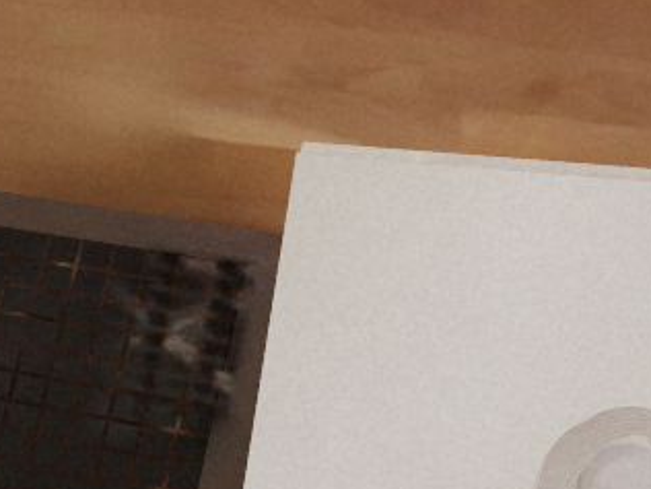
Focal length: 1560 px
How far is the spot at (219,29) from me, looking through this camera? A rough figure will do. 5ft.
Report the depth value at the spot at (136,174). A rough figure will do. 5ft.
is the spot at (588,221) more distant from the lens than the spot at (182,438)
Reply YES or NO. NO.
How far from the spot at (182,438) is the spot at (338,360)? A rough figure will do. 2ft.
